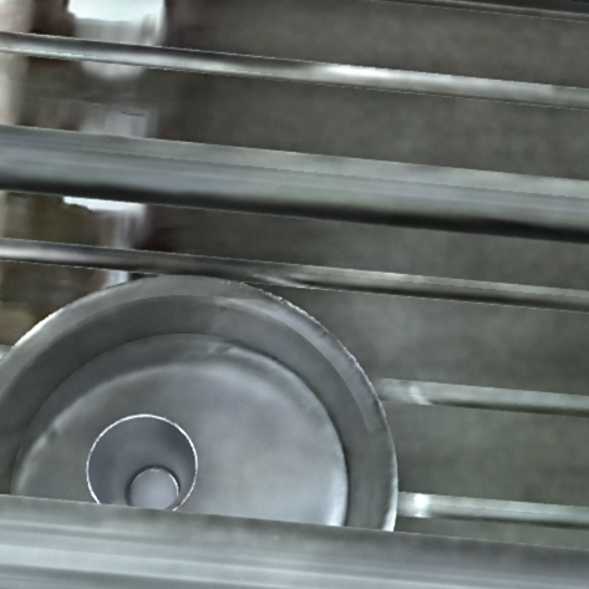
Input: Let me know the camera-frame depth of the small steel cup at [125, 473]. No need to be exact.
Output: It's 0.71 meters away.
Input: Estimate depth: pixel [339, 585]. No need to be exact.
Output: About 0.24 meters.
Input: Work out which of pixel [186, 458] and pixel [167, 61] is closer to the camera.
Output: Pixel [186, 458] is closer to the camera.
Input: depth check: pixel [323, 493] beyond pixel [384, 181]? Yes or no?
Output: yes
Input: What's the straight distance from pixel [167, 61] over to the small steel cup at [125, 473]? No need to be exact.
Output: roughly 0.31 meters
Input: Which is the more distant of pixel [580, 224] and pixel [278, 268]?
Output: Farther: pixel [278, 268]
